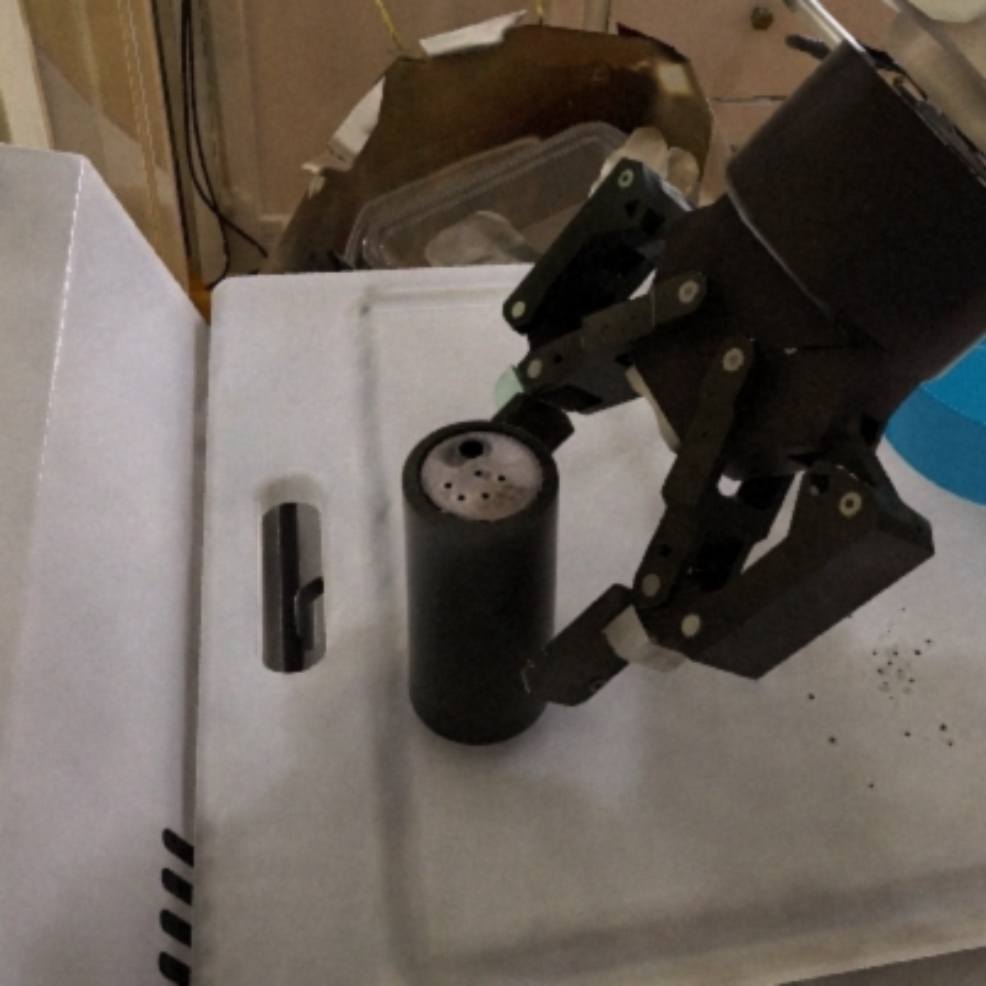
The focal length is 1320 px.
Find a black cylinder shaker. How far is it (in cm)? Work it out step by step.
Location: (472, 670)
Edge pixels: (404, 582), (556, 582)
Span in pixels = 556 - 404 = 152 px
Actual span ≈ 3.8 cm
Distance = focal length × actual span / span in pixels = 1320 × 3.8 / 152 = 33.0 cm
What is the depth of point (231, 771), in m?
0.357
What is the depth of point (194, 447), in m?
0.449
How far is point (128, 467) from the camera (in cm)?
39.6
